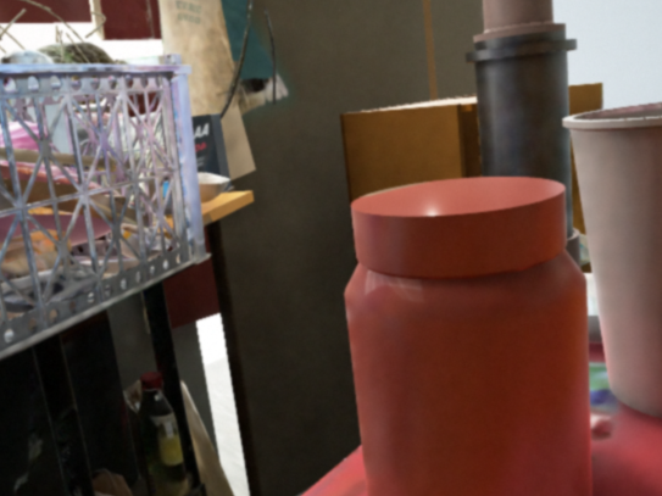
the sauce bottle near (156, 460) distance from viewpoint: 91.7 cm
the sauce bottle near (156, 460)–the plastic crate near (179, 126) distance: 51.8 cm
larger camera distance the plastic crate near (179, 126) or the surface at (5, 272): The plastic crate near (179, 126)
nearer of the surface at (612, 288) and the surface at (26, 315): The surface at (612, 288)
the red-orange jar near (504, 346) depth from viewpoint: 13.2 cm
